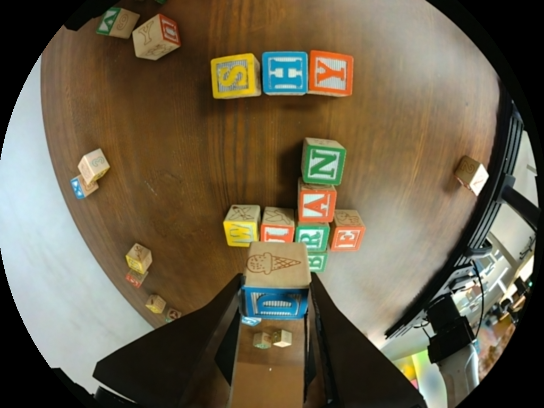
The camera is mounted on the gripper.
Operator: Report the depth value at the wooden block at pixel (240, 79).
[a] 2.4 inches [b] 4.3 inches [c] 1.4 inches
Robot: b
Operator: Range to point (406, 321)?
[a] 5.5 inches [b] 23.7 inches [c] 11.4 inches [d] 49.3 inches
Robot: c
Operator: dist point (392, 200) to the wooden block at pixel (240, 79)?
[a] 7.2 inches [b] 3.9 inches
Robot: a
